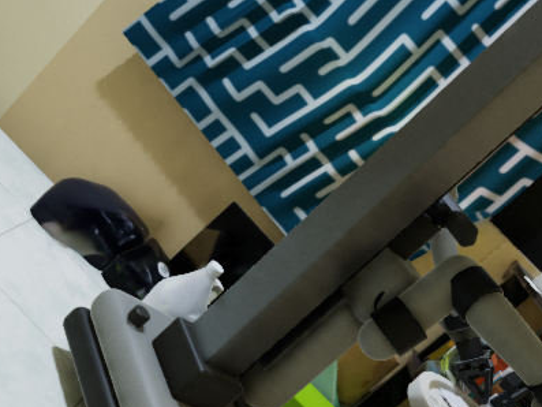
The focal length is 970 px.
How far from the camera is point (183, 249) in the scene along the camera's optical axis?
2.566m

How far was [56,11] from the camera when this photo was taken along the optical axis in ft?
8.522

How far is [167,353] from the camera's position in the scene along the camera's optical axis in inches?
73.70

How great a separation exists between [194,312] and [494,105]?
918 mm

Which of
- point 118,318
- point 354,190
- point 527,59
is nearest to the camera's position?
point 527,59

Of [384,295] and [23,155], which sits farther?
[23,155]

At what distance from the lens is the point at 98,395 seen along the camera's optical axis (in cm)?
183.0

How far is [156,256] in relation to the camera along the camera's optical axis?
253.2 cm

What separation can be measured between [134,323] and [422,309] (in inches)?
22.22

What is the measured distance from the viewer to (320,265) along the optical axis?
176.7 cm

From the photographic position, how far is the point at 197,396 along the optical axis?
1.829 m

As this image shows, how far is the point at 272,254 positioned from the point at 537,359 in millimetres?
501

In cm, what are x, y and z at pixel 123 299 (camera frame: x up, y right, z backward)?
(-19.8, -30.3, -196.9)

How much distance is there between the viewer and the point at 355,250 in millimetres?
1776

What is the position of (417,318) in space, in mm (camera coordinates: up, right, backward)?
(-207, 260, -1757)

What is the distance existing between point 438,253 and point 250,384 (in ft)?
1.820

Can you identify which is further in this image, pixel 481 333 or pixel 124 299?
pixel 124 299

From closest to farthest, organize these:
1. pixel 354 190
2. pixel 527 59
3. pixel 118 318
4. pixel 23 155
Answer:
pixel 527 59
pixel 354 190
pixel 118 318
pixel 23 155

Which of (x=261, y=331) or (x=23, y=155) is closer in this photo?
(x=261, y=331)

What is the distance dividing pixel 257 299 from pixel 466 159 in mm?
451

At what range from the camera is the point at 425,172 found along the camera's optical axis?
5.628 ft

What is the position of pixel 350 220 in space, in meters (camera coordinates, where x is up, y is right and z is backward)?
(-0.031, 0.140, -1.746)

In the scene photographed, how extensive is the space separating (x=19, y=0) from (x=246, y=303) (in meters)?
1.258
